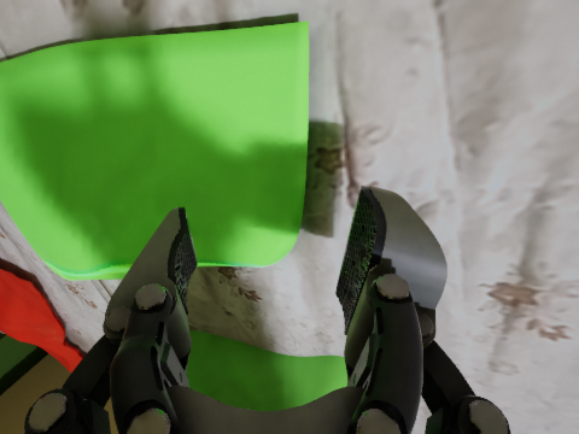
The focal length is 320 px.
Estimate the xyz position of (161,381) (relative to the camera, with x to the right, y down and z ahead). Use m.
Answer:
(-0.027, 0.034, 0.065)

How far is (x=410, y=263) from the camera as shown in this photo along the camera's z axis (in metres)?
0.09

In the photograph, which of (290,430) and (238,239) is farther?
(238,239)

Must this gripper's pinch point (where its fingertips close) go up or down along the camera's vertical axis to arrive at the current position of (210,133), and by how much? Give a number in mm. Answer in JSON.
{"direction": "up", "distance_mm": 35}

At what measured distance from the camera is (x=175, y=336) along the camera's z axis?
0.09m

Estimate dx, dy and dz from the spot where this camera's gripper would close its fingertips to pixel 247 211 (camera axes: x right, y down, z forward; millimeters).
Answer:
(-14, 0, 32)

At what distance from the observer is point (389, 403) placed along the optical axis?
0.06 metres

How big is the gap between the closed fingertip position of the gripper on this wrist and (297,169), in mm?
22

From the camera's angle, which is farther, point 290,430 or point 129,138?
point 129,138

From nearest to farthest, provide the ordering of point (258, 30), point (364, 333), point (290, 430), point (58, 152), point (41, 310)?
point (290, 430)
point (364, 333)
point (258, 30)
point (58, 152)
point (41, 310)

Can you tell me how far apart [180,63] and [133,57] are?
25 millimetres

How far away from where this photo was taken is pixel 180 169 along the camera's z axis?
0.536ft

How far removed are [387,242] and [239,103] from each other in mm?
84

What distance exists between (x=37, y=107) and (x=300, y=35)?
157 millimetres

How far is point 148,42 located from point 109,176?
3.30 inches

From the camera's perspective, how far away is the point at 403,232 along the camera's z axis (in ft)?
0.29

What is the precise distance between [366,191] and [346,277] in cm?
4.0

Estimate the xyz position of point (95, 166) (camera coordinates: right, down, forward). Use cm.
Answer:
(-11.3, -2.9, 17.8)

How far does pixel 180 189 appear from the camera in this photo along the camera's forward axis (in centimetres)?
17.2

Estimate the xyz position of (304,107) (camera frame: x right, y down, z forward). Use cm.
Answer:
(0.5, -4.2, 12.3)

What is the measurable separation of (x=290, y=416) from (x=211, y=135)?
117 mm

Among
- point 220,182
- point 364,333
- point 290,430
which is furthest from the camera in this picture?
point 220,182

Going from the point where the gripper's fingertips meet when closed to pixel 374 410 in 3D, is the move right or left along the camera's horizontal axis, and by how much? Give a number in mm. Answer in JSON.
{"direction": "right", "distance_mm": 24}

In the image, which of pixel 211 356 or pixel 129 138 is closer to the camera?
pixel 129 138

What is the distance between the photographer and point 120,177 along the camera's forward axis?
0.18 meters

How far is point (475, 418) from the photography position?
7.3cm

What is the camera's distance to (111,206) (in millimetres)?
193
